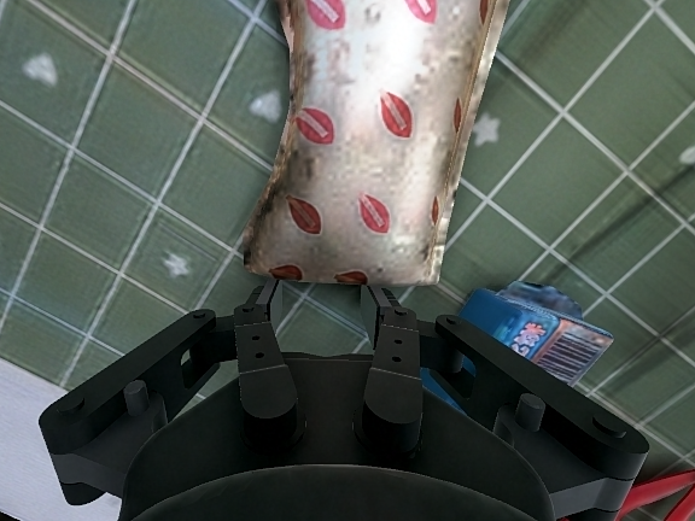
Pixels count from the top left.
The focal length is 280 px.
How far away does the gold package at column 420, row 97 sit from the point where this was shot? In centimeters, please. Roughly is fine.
12 centimeters or so.

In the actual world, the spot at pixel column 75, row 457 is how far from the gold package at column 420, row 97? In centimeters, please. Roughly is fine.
My estimate is 15 centimeters.

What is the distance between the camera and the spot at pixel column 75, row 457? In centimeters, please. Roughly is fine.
5 centimeters, roughly.

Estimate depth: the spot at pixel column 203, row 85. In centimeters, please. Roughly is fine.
The camera is 12 centimeters from the spot at pixel column 203, row 85.

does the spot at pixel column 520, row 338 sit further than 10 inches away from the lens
no

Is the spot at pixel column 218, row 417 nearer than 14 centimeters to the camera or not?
yes

